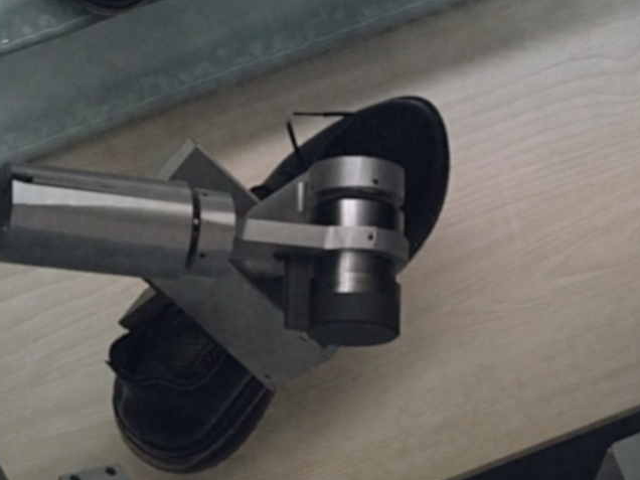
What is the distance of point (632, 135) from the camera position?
2.65m

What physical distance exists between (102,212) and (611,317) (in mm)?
584

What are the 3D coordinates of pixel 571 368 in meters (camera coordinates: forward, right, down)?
(2.599, 0.159, 0.082)

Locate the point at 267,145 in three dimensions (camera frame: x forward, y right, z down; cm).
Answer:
(263.8, -3.4, -6.1)

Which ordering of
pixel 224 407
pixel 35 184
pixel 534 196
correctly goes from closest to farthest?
pixel 35 184
pixel 224 407
pixel 534 196

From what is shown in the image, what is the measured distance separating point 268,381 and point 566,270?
12.44 inches

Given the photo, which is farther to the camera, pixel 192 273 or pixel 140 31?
pixel 140 31

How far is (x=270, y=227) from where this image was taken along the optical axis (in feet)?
7.04

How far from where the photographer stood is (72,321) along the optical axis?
8.522 ft

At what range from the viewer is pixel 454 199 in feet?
8.63

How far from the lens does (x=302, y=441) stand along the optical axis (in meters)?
2.58

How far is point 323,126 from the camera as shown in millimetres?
2643

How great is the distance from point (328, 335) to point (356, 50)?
52.2cm

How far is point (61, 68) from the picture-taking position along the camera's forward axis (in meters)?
2.64

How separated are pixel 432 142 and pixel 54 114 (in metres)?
0.29

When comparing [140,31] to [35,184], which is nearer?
[35,184]

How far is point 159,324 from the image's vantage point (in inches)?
95.94

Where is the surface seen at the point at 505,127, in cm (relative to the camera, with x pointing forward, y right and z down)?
(264.7, 12.0, -7.3)

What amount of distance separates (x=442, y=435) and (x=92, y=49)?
339 mm

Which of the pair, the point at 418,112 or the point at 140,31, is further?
the point at 140,31

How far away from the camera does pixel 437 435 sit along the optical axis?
2.58 m

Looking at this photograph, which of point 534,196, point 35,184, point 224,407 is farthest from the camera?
point 534,196

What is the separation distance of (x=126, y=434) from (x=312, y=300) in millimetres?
353
